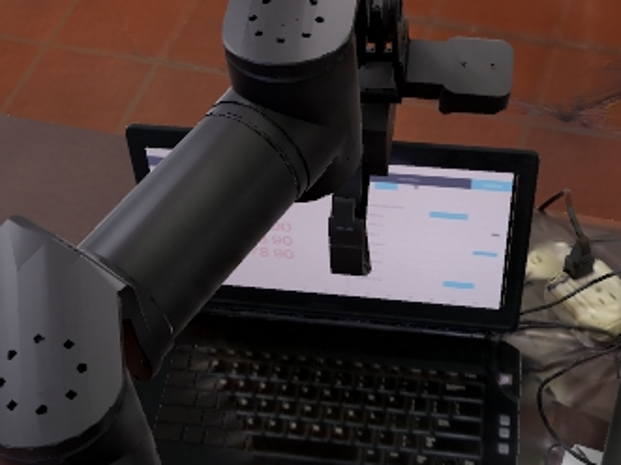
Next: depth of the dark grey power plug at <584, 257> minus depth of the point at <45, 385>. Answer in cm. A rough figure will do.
62
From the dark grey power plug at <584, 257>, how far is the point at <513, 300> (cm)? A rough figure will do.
10
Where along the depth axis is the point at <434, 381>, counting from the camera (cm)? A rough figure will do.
112
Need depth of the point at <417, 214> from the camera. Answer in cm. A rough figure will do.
105
